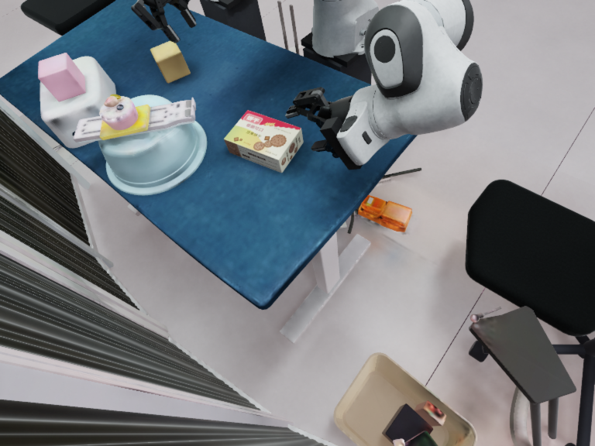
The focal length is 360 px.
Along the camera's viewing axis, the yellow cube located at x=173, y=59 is 980 mm out.
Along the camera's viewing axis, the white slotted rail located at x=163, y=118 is 783 mm out.
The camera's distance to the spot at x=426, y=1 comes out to 466 mm.
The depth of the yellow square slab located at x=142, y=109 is 788 mm.
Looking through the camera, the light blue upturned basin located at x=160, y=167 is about 807 mm away.
